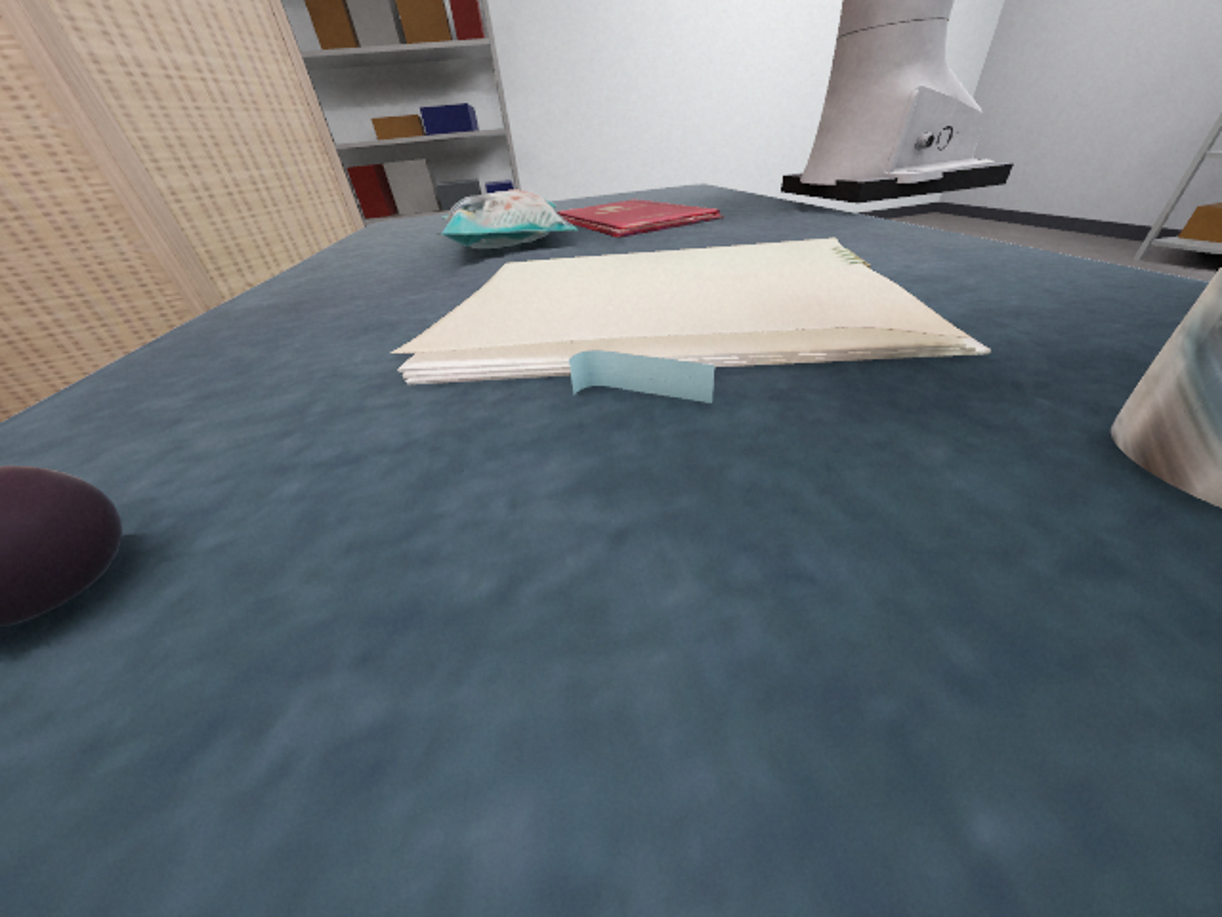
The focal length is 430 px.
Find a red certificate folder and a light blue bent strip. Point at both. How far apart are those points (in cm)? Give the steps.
Red certificate folder: at (646, 220), depth ≈ 54.2 cm
Light blue bent strip: at (648, 377), depth ≈ 19.8 cm
Difference in the image plane ≈ 26.5 cm
Depth difference = 54.2 - 19.8 = 34.4 cm
Straight-line distance = √(difference in the image plane² + depth difference²) = √(26.5² + 34.4²) = 43.4 cm
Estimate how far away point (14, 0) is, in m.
0.626
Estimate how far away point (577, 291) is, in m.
0.311
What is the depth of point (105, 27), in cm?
71.4
